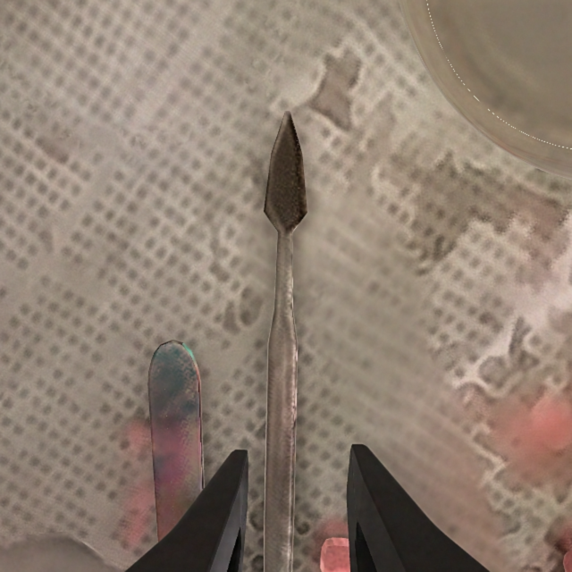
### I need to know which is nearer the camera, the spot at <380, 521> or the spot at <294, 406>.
The closer one is the spot at <380, 521>.

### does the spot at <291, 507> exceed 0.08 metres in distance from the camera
yes

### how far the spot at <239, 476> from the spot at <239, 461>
My estimate is 0.007 metres.

